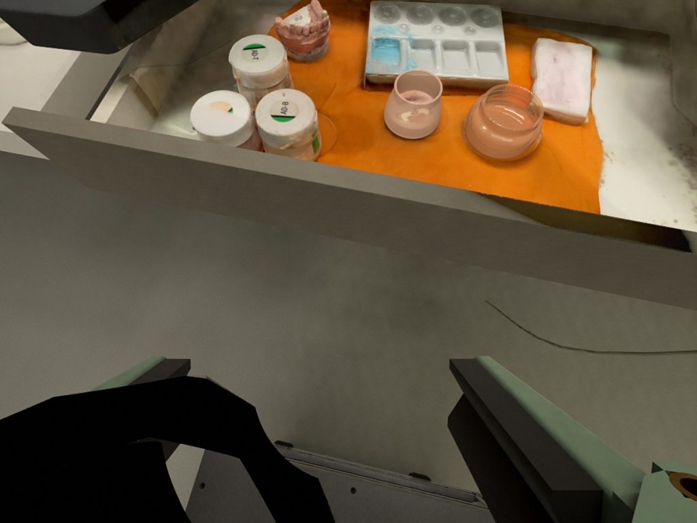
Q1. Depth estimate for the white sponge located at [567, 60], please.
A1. 39.5 cm.

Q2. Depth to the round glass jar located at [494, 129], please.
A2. 32.9 cm.

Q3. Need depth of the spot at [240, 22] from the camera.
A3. 44.0 cm.

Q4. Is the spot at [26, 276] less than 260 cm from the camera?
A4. Yes.

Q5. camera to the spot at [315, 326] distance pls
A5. 101.7 cm.

